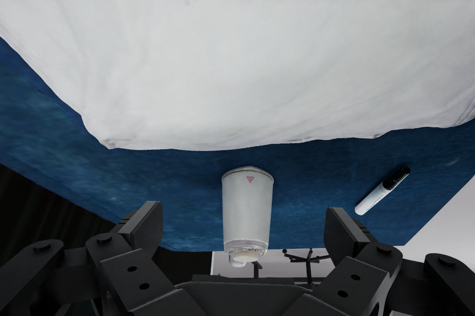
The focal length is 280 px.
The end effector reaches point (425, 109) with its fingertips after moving 0.168 metres right, 0.051 metres up and 0.125 metres forward.
